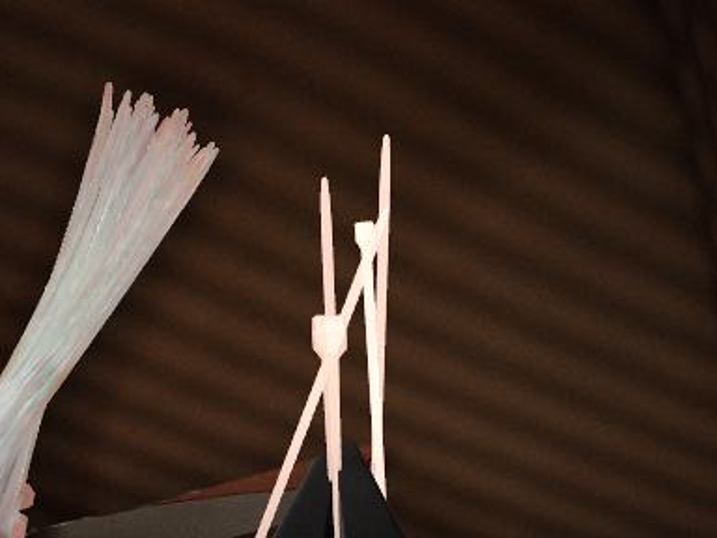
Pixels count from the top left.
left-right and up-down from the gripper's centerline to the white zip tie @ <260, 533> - Left: 1.7 centimeters, down: 3.0 centimeters.
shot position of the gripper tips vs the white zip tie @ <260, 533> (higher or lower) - Higher.
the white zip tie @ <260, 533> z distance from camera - 13.6 centimeters.
